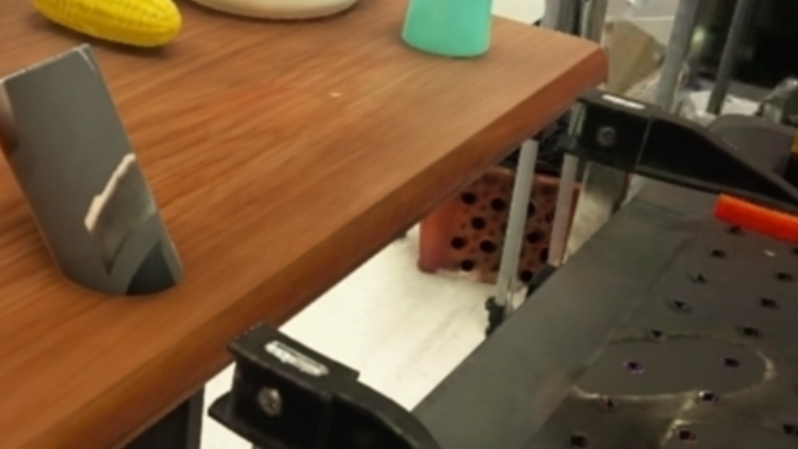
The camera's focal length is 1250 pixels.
Quick one: the clamp at (338, 429) or the dark grey cylinder at (44, 144), which is farther out from the camera? Reply in plain English. Answer: the dark grey cylinder
How long is the dark grey cylinder at (44, 144), measured along its longest visible side? Reply in plain English. Answer: It's about 84 millimetres long.
Not the length, the width: how wide is the dark grey cylinder at (44, 144)? Reply in plain English. Answer: 41 millimetres
Estimate how far the yellow corn cob at (66, 5) lies from the clamp at (338, 429) in the physical scene. Reply in plain English. Answer: 383 millimetres
